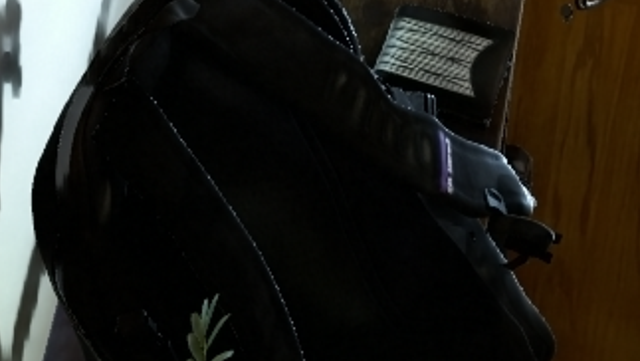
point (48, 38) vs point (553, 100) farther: point (553, 100)
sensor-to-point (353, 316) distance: 2.14 metres
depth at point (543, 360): 2.25 metres
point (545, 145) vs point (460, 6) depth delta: 0.83 metres
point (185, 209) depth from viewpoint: 2.03 metres
